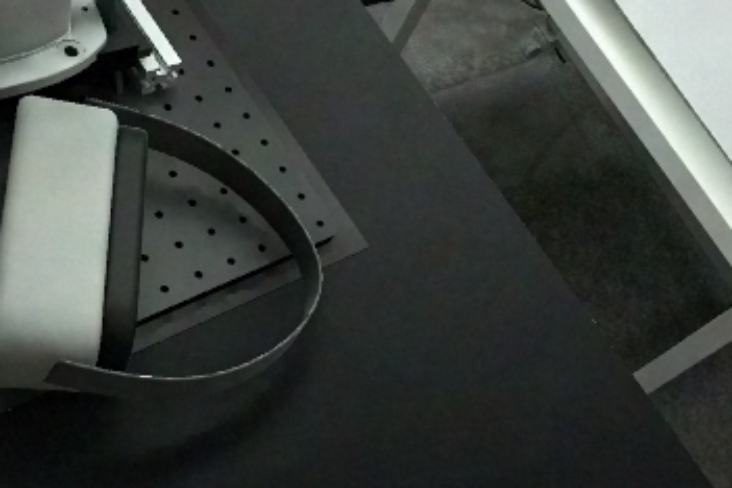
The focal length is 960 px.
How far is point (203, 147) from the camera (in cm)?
64.9
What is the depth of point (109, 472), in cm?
58.3
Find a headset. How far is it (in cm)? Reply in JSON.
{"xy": [67, 245], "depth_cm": 54.0}
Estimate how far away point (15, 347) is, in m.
0.513
